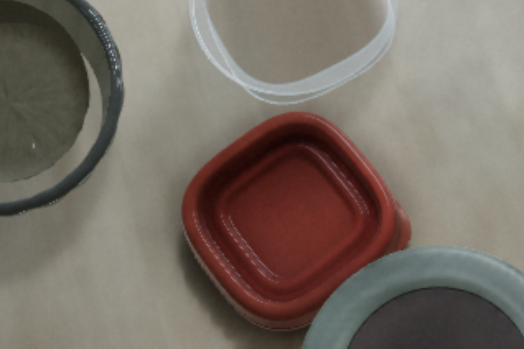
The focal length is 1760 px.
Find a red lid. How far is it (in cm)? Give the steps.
Position in the image: (279, 239)
Edge pixels: (212, 279), (365, 157)
Size in pixels = √((365 − 212)² + (279 − 157)²) = 196 px
Physical size ≈ 6.7 cm
Depth = focal length × physical size / size in pixels = 1760 × 6.7 / 196 = 60.2 cm
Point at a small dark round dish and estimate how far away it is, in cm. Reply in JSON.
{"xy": [17, 51], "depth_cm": 64.1}
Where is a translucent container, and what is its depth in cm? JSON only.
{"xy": [262, 7], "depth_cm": 58.0}
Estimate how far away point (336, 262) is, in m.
0.598
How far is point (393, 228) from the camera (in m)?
0.597
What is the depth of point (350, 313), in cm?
39.0
